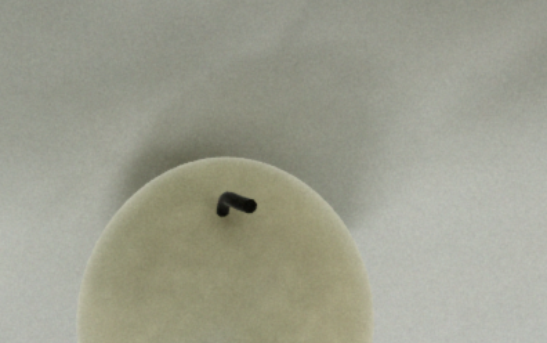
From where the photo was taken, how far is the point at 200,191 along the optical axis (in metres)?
0.131

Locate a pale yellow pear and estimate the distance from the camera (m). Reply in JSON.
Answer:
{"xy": [232, 338], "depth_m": 0.122}

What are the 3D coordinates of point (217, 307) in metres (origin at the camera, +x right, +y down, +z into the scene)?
(-0.011, 0.026, 0.121)

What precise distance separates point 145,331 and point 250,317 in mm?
22

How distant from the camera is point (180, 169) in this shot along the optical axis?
141mm

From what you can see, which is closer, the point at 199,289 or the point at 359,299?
the point at 199,289

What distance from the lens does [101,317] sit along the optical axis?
13.4cm

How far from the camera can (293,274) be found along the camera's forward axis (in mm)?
125

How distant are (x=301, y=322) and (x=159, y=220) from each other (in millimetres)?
35

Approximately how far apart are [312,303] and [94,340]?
0.049m

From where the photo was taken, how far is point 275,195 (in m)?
0.132

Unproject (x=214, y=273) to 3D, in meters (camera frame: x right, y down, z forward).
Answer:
(-0.011, 0.020, 0.121)

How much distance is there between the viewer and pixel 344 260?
0.455 feet

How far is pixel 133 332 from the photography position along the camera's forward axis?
12.7 cm

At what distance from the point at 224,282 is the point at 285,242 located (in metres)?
0.015

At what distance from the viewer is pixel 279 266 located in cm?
12.4
